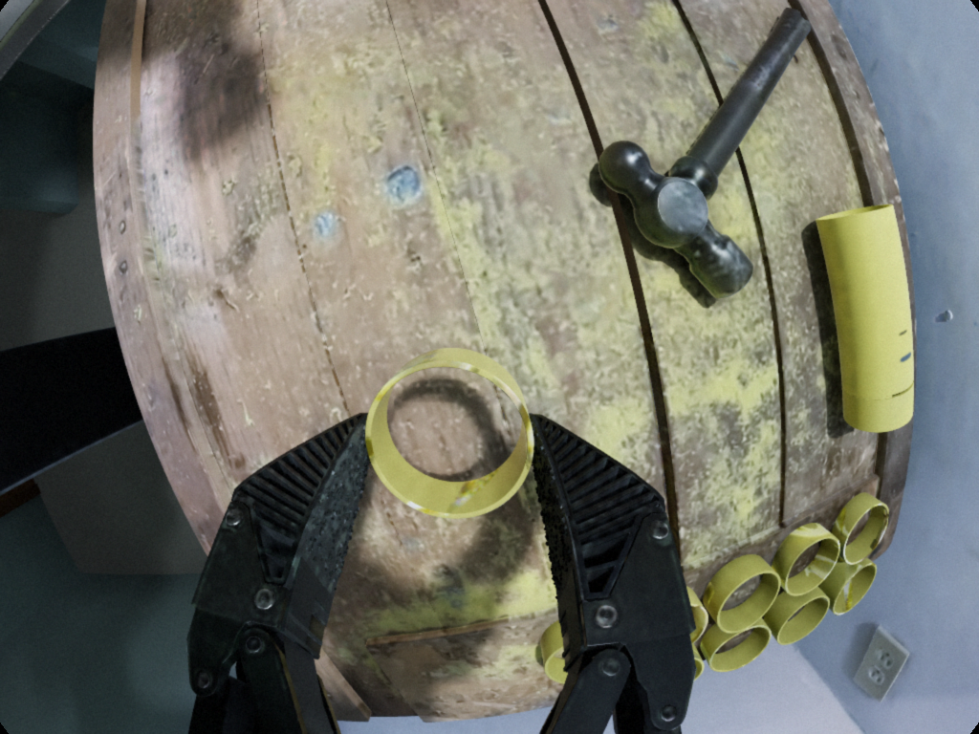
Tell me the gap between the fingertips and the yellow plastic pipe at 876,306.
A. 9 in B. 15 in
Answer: A. 9 in
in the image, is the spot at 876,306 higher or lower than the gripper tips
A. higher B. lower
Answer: A. higher
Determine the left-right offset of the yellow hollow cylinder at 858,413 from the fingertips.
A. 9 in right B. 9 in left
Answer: A. 9 in right
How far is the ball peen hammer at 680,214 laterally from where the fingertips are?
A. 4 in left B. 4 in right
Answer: B. 4 in right
